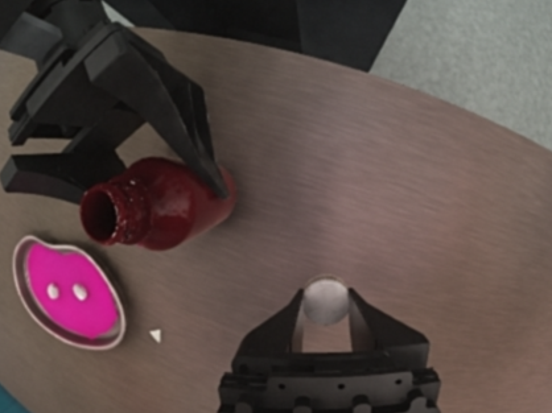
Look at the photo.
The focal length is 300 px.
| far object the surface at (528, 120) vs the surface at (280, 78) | surface at (528, 120) |
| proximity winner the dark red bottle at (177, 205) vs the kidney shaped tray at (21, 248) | dark red bottle |
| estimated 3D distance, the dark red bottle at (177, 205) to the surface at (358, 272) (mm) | 162 |
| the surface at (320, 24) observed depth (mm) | 393 |
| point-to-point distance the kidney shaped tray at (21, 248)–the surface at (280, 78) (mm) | 369 |
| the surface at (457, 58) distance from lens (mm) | 844 |
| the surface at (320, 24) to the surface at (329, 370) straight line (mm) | 455 |
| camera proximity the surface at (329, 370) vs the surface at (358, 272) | surface at (329, 370) |
